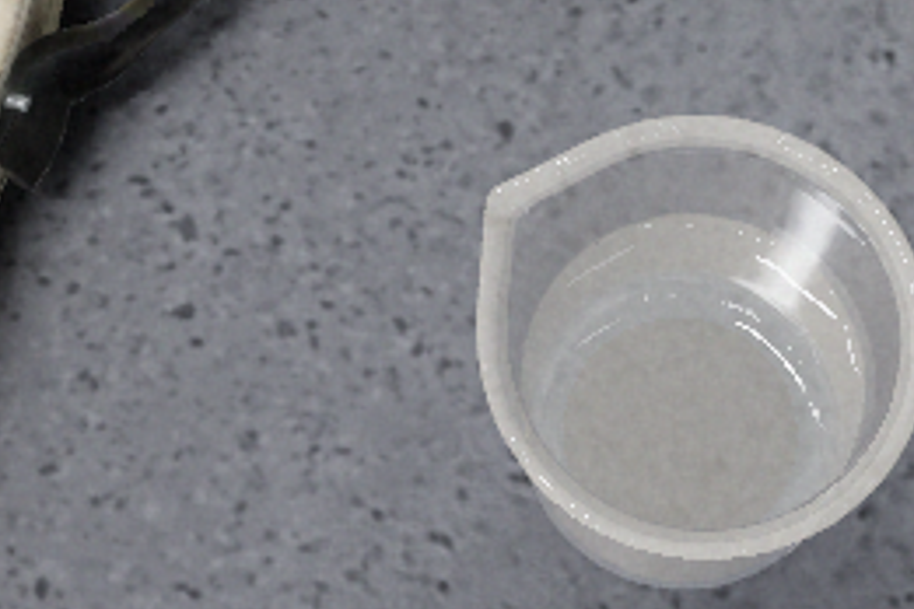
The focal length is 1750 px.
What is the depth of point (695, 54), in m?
0.26
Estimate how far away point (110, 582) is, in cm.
23.7
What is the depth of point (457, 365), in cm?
24.7
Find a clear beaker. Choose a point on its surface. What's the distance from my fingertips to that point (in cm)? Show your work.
Where the fingertips would meet: pixel (500, 501), depth: about 10.5 cm
Clear beaker: pixel (730, 358), depth: about 21.5 cm
Ahead = object depth - fingertip depth = 21.5 - 10.5 = 11.0 cm
Right of the fingertips: about 2.3 cm
Down from the fingertips: about 0.5 cm
Straight-line distance = sqrt(ahead^2 + right^2 + down^2) = sqrt(11.0^2 + 2.3^2 + 0.5^2) = 11.2 cm
